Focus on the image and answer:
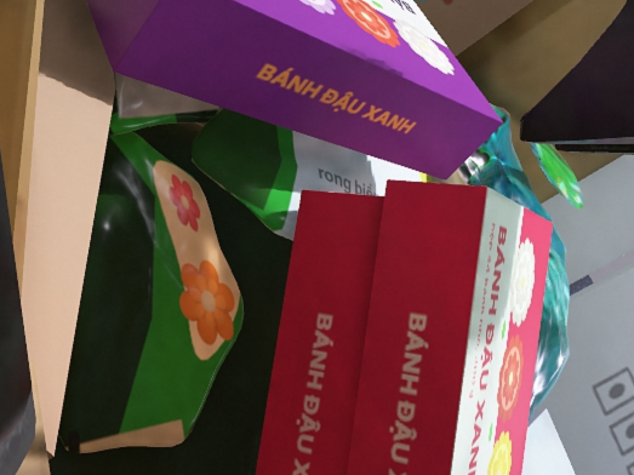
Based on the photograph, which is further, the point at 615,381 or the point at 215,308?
the point at 615,381

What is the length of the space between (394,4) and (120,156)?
202 mm

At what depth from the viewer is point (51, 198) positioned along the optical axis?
0.948 ft

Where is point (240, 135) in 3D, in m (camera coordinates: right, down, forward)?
(-0.042, -0.057, 0.447)

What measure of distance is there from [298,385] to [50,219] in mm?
167

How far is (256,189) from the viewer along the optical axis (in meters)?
0.43

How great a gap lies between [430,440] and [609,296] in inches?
28.72

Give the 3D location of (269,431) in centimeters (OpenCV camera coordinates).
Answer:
(-2.4, 9.8, 40.7)

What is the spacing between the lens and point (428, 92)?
1.392ft

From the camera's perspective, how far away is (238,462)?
447 millimetres

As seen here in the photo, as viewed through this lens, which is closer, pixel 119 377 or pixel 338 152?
pixel 119 377

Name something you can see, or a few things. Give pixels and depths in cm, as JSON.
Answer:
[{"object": "red product box", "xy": [447, 352], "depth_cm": 36.3}]

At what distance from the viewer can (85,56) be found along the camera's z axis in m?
0.35

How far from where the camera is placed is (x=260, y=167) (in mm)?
440

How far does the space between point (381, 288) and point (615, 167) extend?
0.75 m

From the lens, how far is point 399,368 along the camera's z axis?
14.69 inches

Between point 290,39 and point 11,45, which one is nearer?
point 11,45

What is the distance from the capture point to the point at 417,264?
0.37 meters
